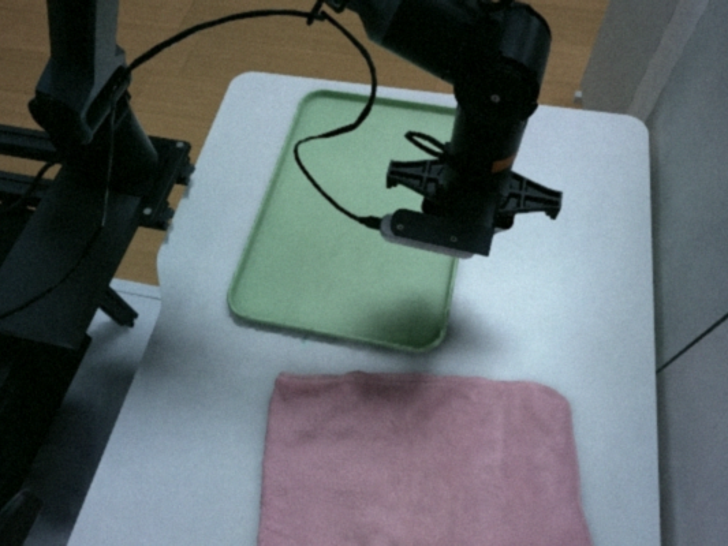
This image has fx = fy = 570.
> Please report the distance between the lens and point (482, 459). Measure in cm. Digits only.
59.0
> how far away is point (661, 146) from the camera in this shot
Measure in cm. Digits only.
76.6
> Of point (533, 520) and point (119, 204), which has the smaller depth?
point (533, 520)
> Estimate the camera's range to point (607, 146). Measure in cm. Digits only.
77.9
